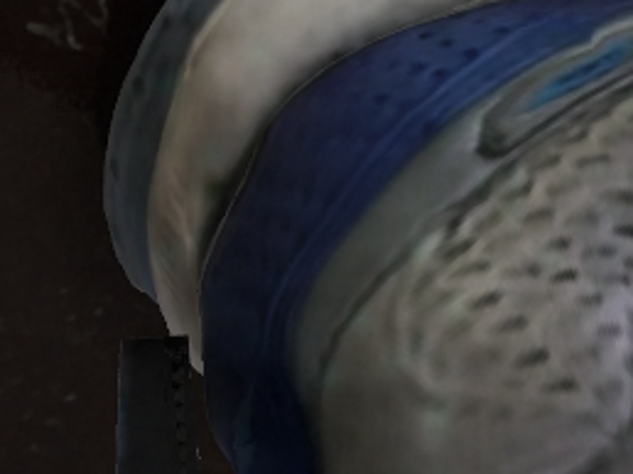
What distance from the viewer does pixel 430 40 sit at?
0.176m

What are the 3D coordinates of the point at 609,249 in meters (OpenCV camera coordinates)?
(0.027, 0.001, 0.148)

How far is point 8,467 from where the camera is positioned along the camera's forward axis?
0.257 metres

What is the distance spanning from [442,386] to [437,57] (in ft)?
0.154

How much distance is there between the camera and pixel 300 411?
154mm

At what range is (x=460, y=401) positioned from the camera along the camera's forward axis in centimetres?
14.0

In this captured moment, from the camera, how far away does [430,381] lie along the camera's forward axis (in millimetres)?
141

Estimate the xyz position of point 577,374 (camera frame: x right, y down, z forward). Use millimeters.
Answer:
(23, 12, 141)

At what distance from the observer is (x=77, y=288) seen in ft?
0.787

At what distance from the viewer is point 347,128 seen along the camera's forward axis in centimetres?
17.2

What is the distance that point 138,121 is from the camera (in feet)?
0.666

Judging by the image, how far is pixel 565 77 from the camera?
162mm

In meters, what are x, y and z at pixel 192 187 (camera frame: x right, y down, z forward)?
(-0.015, -0.006, 0.190)

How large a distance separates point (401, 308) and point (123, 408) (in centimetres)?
2.7
